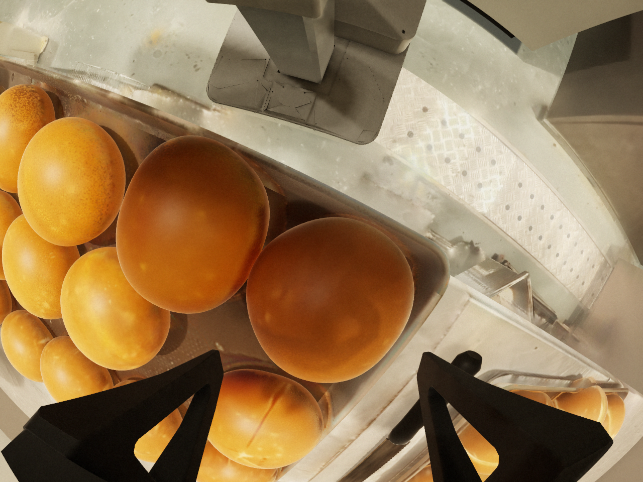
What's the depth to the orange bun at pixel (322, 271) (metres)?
about 0.126 m
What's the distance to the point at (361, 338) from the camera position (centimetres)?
about 12.7 cm
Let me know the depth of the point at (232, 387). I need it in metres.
about 0.180 m
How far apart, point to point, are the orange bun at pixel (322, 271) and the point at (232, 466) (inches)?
about 9.1 in
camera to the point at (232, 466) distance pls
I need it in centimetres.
about 20.0 cm
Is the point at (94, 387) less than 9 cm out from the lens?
no
